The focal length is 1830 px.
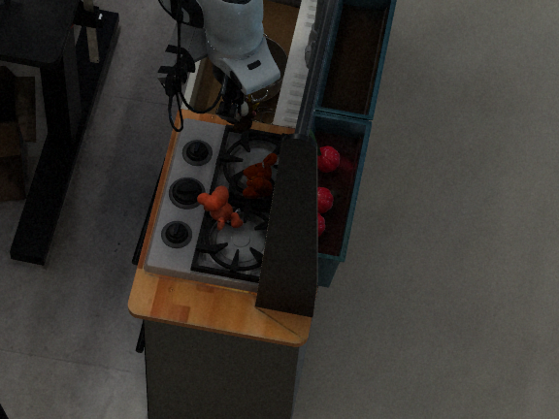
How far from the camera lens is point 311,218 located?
104.29 inches

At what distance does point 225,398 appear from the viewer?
10.638ft

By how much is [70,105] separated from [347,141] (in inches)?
32.78

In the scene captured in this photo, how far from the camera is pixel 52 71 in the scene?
3.459 meters

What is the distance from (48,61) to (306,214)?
1.904ft

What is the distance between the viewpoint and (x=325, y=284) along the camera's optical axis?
2.881 metres

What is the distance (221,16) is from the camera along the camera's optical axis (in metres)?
2.684

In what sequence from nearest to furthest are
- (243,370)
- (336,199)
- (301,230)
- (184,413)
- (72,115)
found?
(301,230), (336,199), (243,370), (184,413), (72,115)

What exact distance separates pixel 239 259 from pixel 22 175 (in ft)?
2.709

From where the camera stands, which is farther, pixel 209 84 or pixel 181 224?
pixel 209 84

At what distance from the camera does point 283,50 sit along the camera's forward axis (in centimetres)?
322.2

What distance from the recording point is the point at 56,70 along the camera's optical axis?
11.332 feet

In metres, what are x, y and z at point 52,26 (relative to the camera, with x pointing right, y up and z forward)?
(-0.371, 0.300, 3.001)

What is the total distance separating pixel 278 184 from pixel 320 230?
24.8 cm

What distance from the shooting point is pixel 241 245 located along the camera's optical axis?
116.17 inches

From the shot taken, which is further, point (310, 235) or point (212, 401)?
point (212, 401)

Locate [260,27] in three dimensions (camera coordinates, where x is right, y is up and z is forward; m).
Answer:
(-0.029, 0.275, 2.761)

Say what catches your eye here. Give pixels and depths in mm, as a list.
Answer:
- stove knob [189, 187]: 2988 mm
- orange red toy [259, 188]: 2946 mm
- teal planter box [359, 130]: 2921 mm
